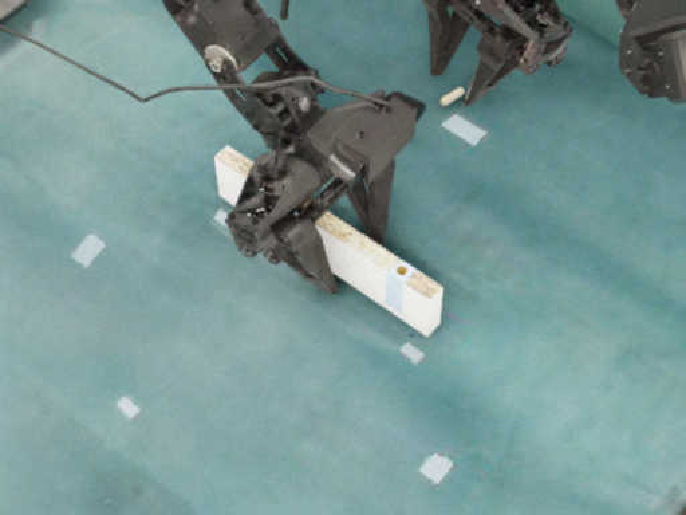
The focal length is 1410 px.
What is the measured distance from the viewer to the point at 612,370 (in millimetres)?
1096

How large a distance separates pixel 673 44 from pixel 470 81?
45.6 cm

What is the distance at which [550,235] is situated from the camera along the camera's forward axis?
3.845 ft

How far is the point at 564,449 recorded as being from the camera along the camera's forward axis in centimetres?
105.7

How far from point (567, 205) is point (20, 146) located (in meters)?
0.478

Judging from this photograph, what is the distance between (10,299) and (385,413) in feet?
1.052

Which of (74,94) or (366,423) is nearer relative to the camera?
(366,423)

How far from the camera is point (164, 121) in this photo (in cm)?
124.8

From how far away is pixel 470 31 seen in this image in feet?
4.292

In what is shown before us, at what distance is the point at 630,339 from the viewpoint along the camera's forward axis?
1112 millimetres

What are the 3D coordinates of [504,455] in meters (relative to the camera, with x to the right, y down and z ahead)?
(0.121, 0.148, 1.055)

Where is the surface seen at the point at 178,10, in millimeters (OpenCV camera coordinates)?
(-120, -181, 1028)

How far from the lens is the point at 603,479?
1.042 m

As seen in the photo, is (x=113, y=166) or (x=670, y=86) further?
(x=113, y=166)

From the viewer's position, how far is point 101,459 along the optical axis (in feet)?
3.464

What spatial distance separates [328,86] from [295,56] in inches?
3.17

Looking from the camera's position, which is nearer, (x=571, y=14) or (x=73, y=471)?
(x=73, y=471)

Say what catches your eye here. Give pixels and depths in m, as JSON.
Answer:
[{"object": "long board", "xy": [346, 258], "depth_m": 1.119}]
